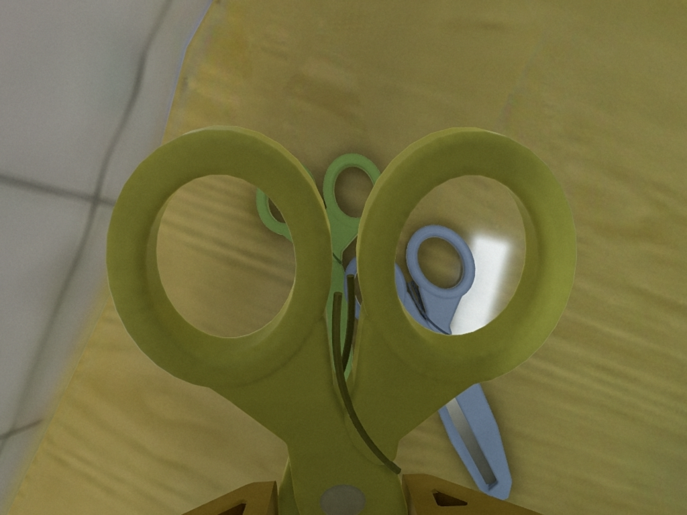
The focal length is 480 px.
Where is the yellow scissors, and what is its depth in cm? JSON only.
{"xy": [354, 418], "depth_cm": 7.2}
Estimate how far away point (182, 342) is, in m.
0.068
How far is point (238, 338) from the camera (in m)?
0.073
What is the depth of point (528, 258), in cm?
6.9
